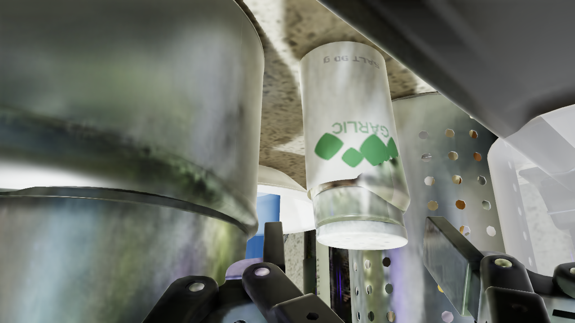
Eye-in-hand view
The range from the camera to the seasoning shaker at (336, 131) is 182 millimeters.
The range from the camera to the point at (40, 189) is 127 millimeters.
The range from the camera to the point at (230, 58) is 169 millimeters.
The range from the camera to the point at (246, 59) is 181 millimeters.
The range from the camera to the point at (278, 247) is 137 millimeters.
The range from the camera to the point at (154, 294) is 132 millimeters.
